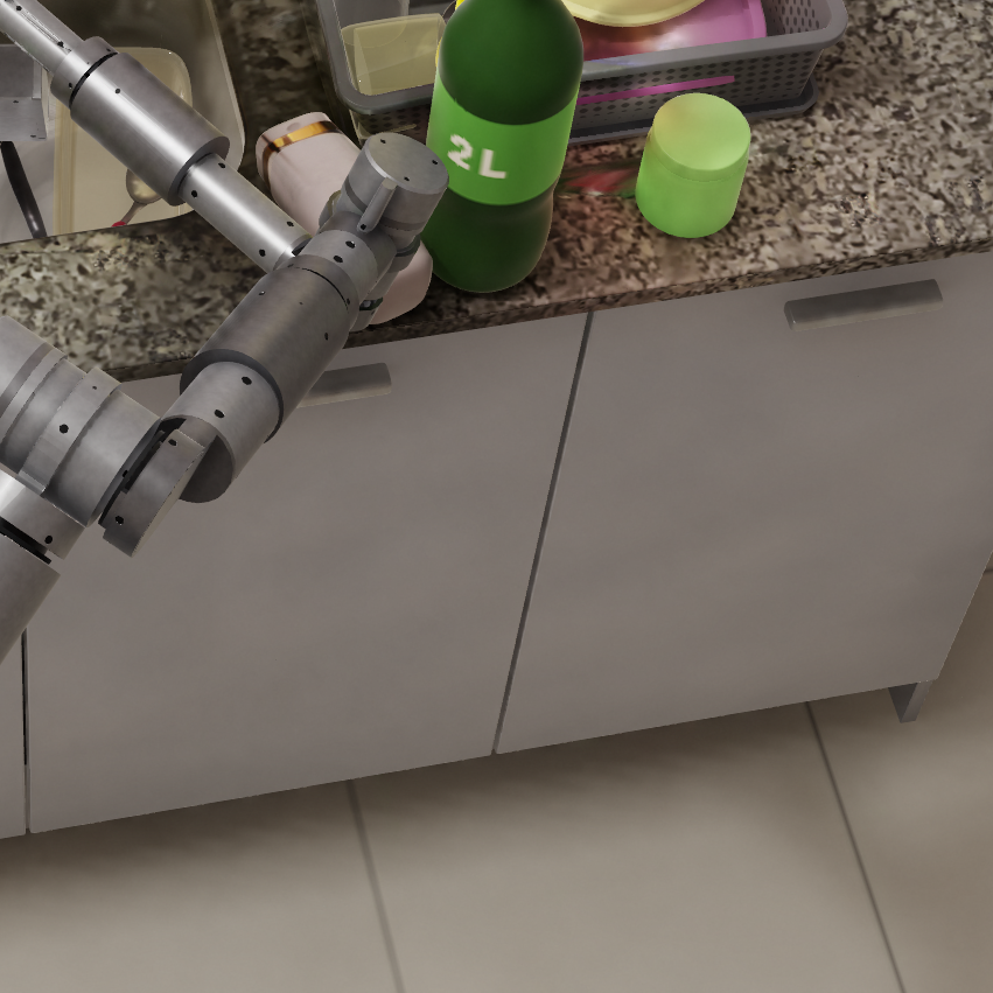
Q: The small jar near (711, 156) from the green bottle near (516, 92), distance? I need it in metres. A rough figure will do. Leave out the unit.
A: 0.2
Q: If you measured the small jar with a tape, what would you get along its longest side? I need it in metres. A rough figure will do. Leave out the unit.
A: 0.1
Q: For the small jar, is its width over 0.031m? Yes or no?
A: Yes.
